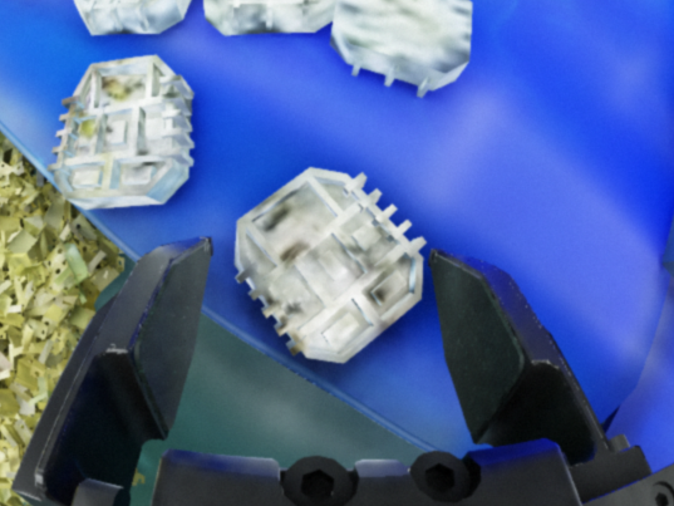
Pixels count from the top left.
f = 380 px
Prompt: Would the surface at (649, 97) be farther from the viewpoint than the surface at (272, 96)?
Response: Yes.

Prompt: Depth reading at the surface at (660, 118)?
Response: 135 millimetres.

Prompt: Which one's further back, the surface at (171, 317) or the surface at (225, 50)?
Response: The surface at (225, 50).

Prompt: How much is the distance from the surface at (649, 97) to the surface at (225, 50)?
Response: 198 millimetres.

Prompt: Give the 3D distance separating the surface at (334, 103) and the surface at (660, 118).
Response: 166 millimetres.

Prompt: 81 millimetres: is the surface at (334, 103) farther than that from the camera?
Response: Yes.

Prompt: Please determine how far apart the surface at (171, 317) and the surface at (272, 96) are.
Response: 79 millimetres.

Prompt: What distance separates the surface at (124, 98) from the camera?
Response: 100 millimetres.

